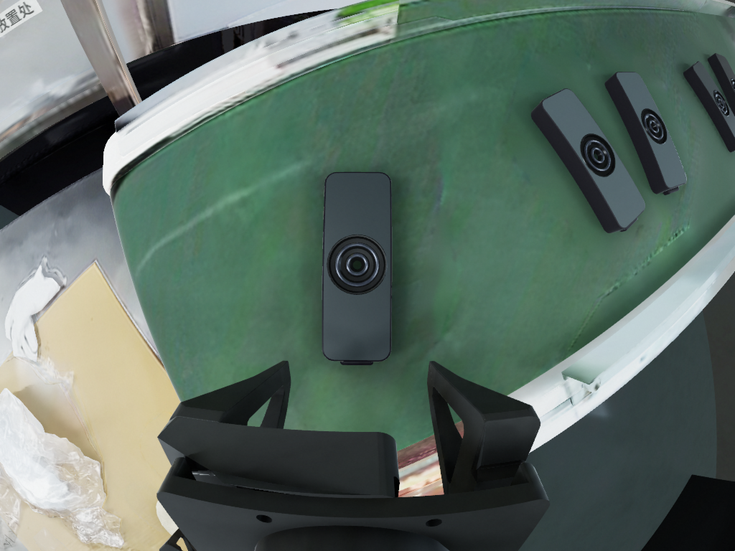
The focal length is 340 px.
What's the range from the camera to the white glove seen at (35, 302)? about 36.4 cm
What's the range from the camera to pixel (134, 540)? about 34.7 cm
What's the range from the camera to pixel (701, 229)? about 24.3 cm
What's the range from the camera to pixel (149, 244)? about 23.8 cm
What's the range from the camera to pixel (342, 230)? about 21.8 cm
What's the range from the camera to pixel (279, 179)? about 24.1 cm
